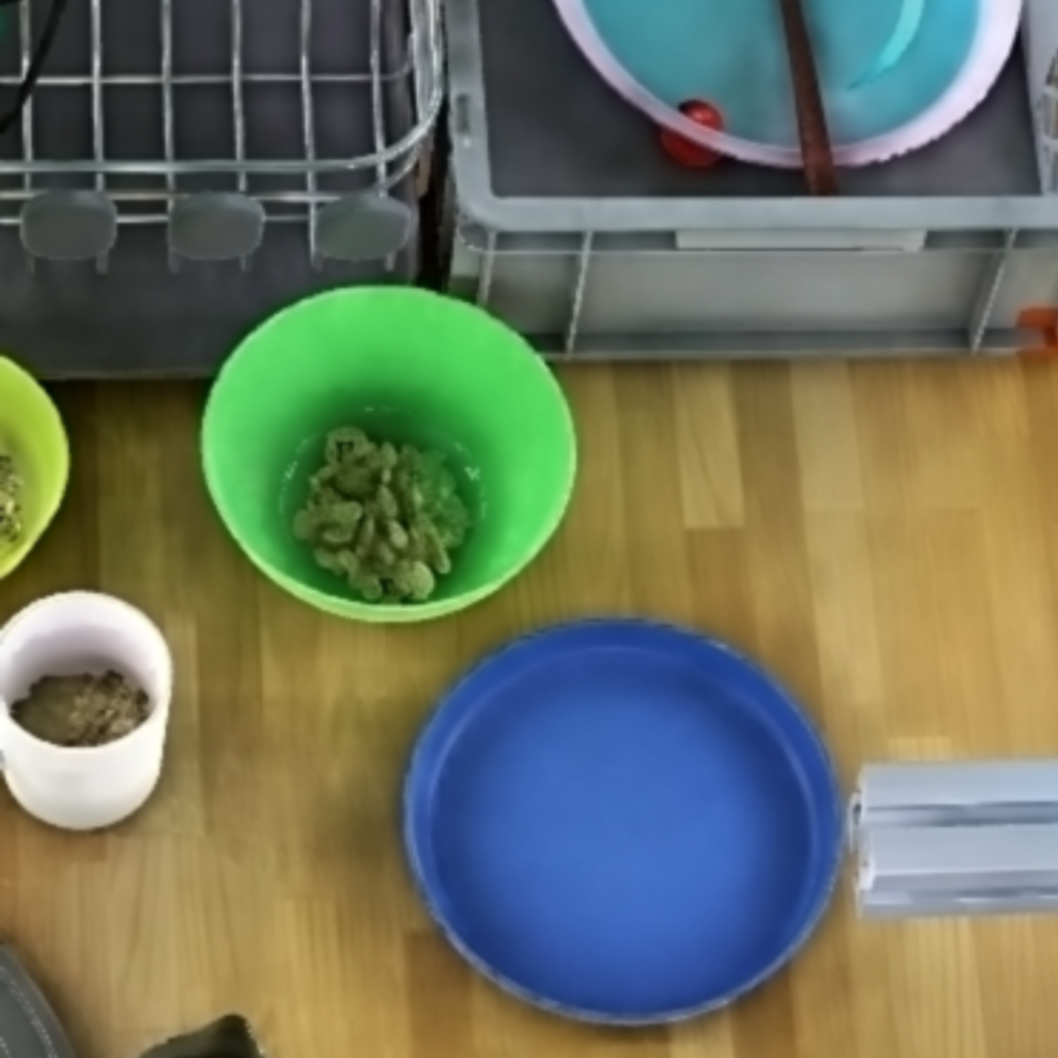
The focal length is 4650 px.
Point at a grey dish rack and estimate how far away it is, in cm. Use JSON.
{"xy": [229, 218], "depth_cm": 193.9}
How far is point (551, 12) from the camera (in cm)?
215.1
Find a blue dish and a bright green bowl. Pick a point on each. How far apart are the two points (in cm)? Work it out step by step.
Blue dish: pixel (580, 868), depth: about 196.2 cm
Bright green bowl: pixel (346, 355), depth: about 202.1 cm
Difference across the image: about 24.4 cm
Depth difference = 202.1 - 196.2 = 5.9 cm
Straight-line distance = sqrt(difference across the image^2 + depth difference^2) = sqrt(24.4^2 + 5.9^2) = 25.1 cm
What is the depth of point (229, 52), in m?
2.088
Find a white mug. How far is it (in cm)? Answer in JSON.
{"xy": [98, 625], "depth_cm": 191.5}
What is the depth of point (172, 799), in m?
1.951
